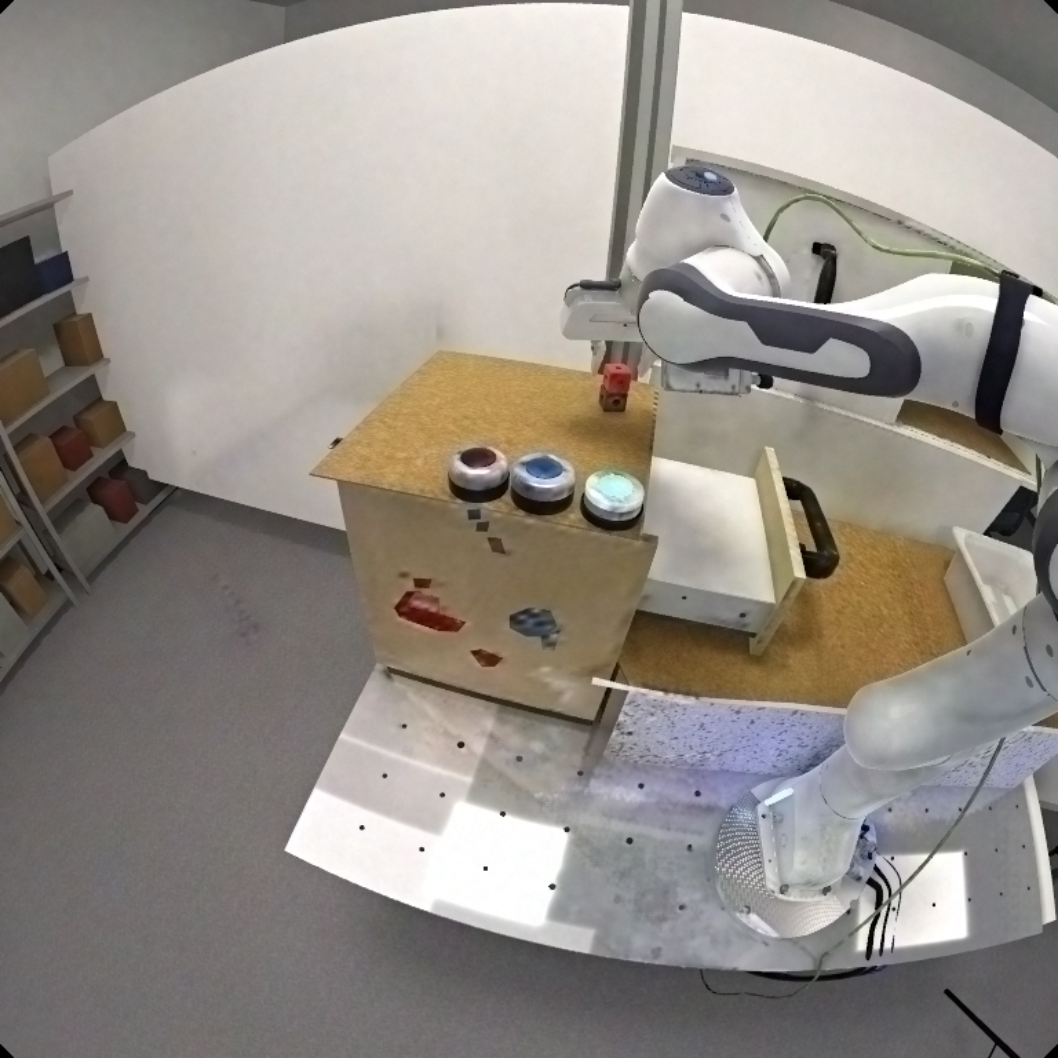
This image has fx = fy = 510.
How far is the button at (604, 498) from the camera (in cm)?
54.3
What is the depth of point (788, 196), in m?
0.613
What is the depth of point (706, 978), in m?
0.983
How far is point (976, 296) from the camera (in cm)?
23.1
